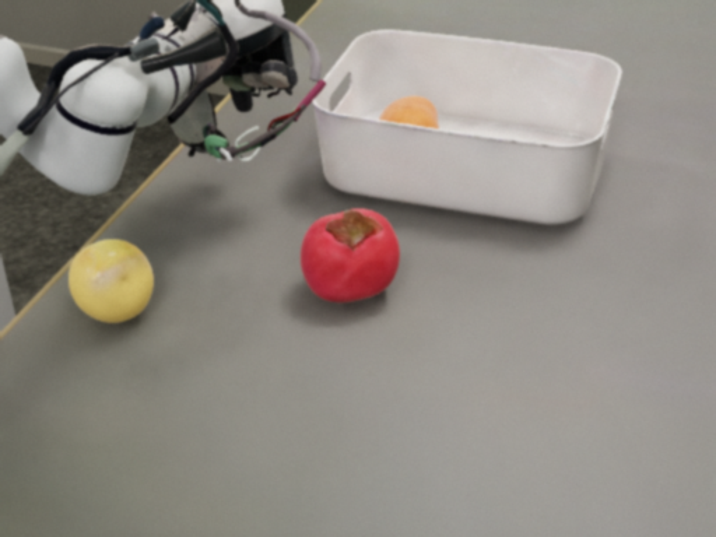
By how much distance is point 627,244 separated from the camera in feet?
3.398

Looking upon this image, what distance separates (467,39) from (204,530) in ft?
2.068

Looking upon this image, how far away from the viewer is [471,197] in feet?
3.484

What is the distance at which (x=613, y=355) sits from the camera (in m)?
0.907

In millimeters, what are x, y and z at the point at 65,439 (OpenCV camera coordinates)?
(-217, 127, 839)

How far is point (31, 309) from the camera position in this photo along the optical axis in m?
0.969

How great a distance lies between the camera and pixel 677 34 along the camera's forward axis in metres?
1.410

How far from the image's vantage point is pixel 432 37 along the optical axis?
1.195 metres

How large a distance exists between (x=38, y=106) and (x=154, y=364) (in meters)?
0.244

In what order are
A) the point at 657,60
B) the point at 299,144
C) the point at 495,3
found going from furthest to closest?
the point at 495,3, the point at 657,60, the point at 299,144

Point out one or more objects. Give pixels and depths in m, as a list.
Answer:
- yellow pear (116, 295): 0.913 m
- white plastic box (541, 129): 1.205 m
- red tomato (339, 259): 0.929 m

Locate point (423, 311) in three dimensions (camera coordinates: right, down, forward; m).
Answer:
(0.055, 0.036, 0.959)

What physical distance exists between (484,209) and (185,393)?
350 mm

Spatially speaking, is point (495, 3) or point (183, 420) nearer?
point (183, 420)

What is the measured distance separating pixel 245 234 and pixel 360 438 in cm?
29.4

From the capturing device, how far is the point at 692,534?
2.478 ft

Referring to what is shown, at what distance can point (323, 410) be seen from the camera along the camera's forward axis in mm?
860

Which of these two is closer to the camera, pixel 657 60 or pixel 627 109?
pixel 627 109
